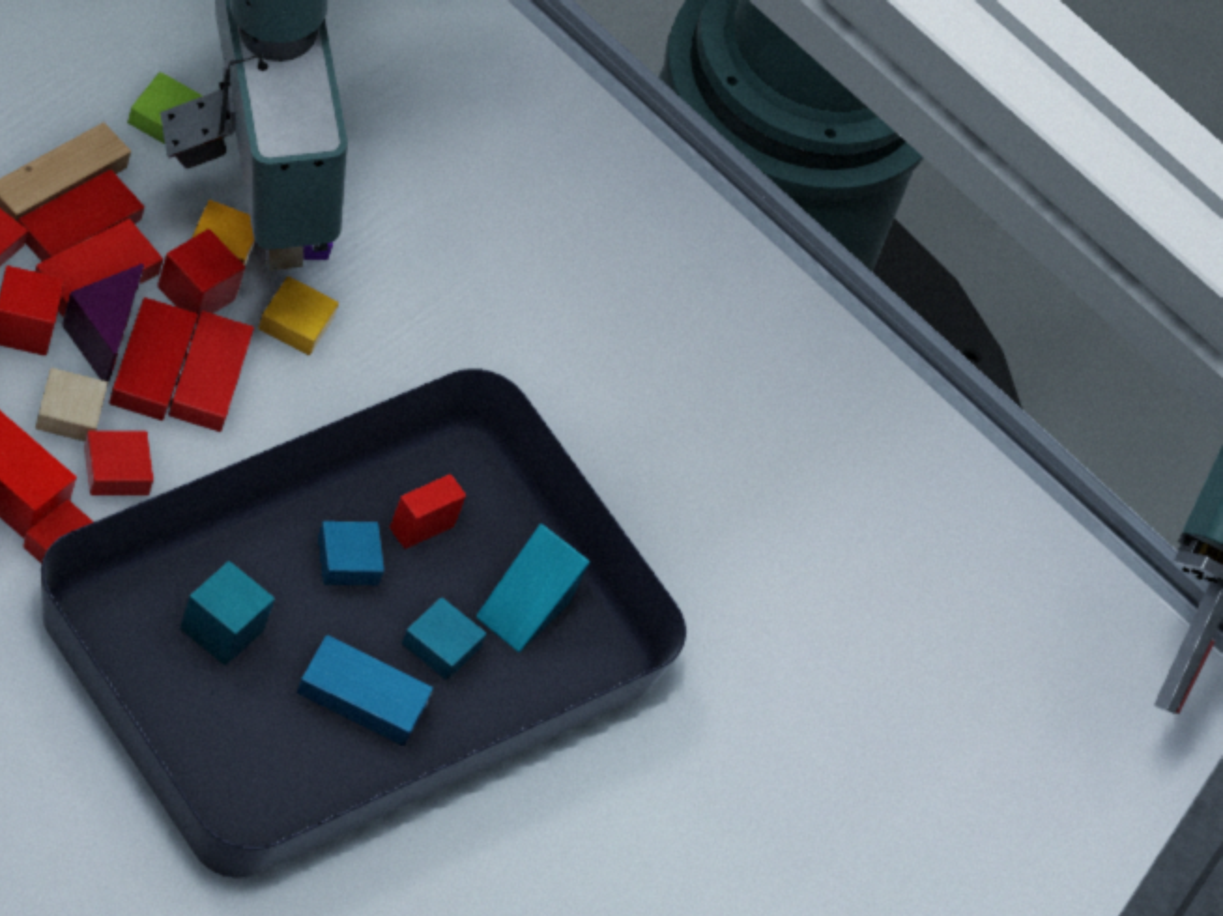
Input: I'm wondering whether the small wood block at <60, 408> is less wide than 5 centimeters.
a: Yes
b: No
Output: a
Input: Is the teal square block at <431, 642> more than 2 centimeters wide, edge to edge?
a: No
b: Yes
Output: b
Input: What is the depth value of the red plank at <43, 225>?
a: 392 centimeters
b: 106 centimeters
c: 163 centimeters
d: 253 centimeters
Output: d
